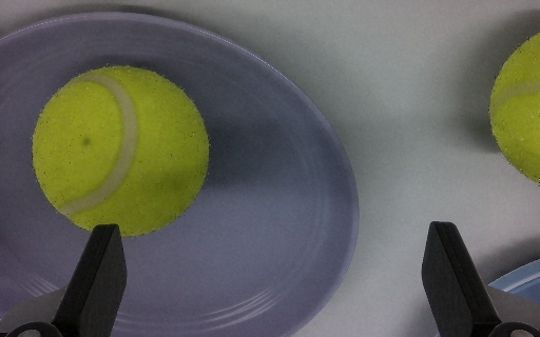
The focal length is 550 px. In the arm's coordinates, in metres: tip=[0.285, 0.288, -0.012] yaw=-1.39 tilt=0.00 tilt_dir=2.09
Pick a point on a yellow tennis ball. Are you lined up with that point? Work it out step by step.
Yellow tennis ball: at (110, 143)
Spot straight below the gripper: (273, 105)
Offset right in the picture ≈ -0.056 m
Offset up in the picture ≈ 0.013 m, after correcting for the viewing angle (in raw pixels, the point is below the landing spot)
Picture right, in the arm's axes = (cos(yaw), sin(yaw)) = (cos(-1.39), sin(-1.39)) = (0.180, -0.984)
Picture up, in the arm's axes = (-sin(yaw), cos(yaw)) = (0.984, 0.180)
Move = offset right × picture right + offset up × picture up = -0.056 × (0.180, -0.984) + 0.013 × (0.984, 0.180) = (0.003, 0.057) m
Target = tip + move = (0.285, 0.288) + (0.003, 0.057) = (0.288, 0.345) m
Length of the move = √(0.003² + 0.057²) = 0.057 m
Lined up (within 0.02 m)? 0.057 ≥ 0.02, so no
